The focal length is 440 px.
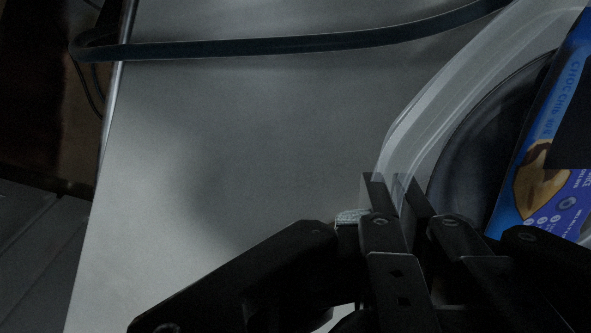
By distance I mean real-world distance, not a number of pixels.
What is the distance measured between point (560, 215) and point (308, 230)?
5.29 inches

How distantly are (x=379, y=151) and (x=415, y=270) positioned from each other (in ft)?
0.562

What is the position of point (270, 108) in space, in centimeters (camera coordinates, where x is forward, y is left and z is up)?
(24.6, 1.4, 3.2)

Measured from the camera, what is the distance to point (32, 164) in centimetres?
118.8

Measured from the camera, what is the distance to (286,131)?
251 mm

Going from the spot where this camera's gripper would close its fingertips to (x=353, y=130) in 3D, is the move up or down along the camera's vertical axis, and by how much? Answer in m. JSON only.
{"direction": "up", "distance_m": 0.032}

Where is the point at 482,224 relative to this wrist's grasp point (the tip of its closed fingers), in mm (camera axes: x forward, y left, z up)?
(42, -55, -16)

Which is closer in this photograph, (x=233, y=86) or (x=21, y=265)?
(x=233, y=86)

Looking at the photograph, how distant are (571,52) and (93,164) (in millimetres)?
1234

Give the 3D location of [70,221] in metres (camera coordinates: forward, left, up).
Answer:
(0.982, 0.501, -0.123)

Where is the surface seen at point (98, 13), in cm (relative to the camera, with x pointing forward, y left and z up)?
(106.6, 47.6, 36.9)

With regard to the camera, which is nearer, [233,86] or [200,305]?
[200,305]

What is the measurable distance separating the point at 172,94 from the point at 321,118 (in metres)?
0.083

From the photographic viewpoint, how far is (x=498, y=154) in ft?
0.642

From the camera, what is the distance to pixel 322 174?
262mm

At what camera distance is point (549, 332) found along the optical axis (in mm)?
76

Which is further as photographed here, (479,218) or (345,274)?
(479,218)

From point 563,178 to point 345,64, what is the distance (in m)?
0.119

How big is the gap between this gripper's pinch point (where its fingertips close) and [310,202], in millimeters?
105

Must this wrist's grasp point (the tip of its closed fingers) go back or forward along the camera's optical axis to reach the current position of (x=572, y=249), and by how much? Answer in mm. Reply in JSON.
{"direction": "back", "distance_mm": 57}

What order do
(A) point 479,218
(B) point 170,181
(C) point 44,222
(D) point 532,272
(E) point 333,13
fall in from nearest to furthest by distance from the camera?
(D) point 532,272, (A) point 479,218, (E) point 333,13, (B) point 170,181, (C) point 44,222

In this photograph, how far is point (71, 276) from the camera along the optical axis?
0.834 meters

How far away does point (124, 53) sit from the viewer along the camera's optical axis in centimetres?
22.0

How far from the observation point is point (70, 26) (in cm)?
107.2

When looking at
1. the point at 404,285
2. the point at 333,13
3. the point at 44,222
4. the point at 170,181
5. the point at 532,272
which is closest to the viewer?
the point at 404,285

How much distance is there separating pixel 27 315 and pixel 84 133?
1.867ft

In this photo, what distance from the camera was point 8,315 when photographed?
707 millimetres
